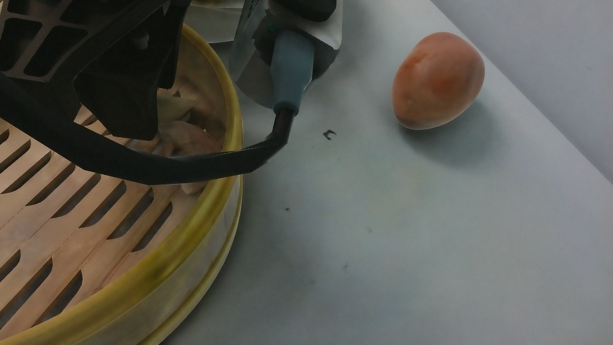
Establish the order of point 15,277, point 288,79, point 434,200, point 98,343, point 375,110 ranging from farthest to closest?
point 375,110
point 434,200
point 15,277
point 98,343
point 288,79

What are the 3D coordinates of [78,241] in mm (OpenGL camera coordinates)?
(-104, -31, -176)

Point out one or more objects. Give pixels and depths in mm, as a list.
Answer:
- potato (442, 93): 258 mm

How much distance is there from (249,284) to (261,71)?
138 mm

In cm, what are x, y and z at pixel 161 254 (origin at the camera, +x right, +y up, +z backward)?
(-5.2, -2.9, -13.7)

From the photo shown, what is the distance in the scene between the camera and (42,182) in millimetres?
191

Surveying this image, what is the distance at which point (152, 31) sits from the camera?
203 mm

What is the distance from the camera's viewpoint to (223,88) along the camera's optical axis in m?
0.197

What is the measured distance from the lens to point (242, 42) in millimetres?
101

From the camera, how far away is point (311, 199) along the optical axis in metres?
0.245

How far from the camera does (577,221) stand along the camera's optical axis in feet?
0.897

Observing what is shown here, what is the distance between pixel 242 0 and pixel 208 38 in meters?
0.085

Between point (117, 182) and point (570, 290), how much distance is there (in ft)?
0.893

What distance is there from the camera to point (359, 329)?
0.201m

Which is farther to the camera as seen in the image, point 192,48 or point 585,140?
point 585,140

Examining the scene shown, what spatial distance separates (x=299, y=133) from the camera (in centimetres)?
27.7

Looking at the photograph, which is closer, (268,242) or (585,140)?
(268,242)

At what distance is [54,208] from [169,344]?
8.5 cm
